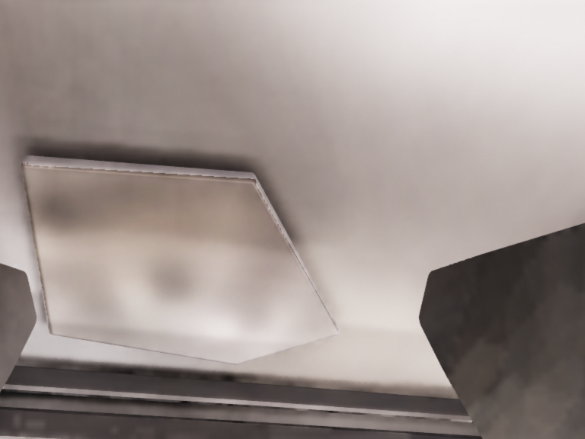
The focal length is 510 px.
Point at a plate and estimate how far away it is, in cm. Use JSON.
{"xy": [190, 254], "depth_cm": 11.0}
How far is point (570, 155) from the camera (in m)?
0.11
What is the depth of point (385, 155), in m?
0.11
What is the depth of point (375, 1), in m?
0.09
